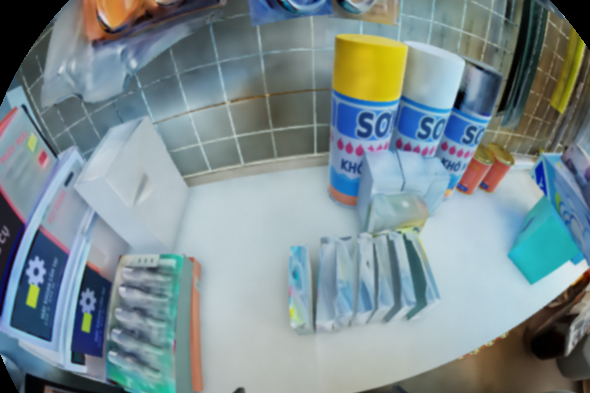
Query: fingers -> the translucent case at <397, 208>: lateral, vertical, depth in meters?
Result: right: 0.078 meters / up: 0.079 meters / forward: 0.128 meters
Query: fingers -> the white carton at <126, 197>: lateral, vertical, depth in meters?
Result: left: 0.186 meters / up: 0.092 meters / forward: 0.103 meters
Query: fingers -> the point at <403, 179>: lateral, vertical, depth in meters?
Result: right: 0.089 meters / up: 0.109 meters / forward: 0.136 meters
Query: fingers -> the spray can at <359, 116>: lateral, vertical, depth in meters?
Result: right: 0.041 meters / up: 0.161 meters / forward: 0.114 meters
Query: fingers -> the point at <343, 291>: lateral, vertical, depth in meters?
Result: right: 0.023 meters / up: 0.013 meters / forward: 0.096 meters
